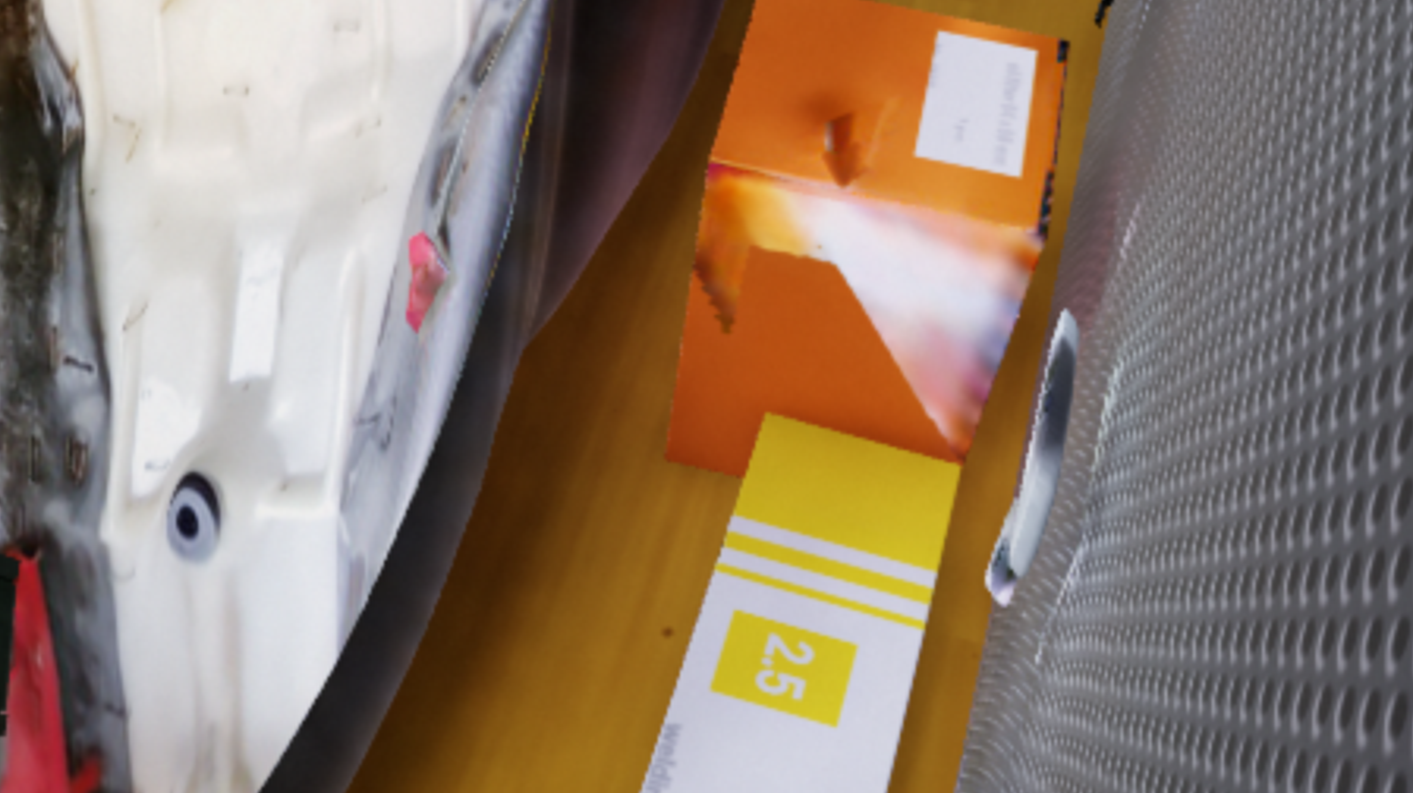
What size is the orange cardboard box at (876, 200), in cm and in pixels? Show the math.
Real span ≈ 12.7 cm
Edge pixels: (831, 430), (915, 10)
Span in the image = √((915 - 831)² + (430 - 10)²) = 428 px
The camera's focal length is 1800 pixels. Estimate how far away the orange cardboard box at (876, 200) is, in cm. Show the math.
Distance from the camera = focal length × real span / span in the image = 1800 × 12.7 / 428 = 53.4 cm
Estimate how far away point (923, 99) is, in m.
0.506
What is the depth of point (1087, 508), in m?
0.407
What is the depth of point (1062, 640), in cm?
39.0
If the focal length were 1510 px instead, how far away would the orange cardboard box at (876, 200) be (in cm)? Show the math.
Distance from the camera = focal length × real span / span in the image = 1510 × 12.7 / 428 = 44.8 cm
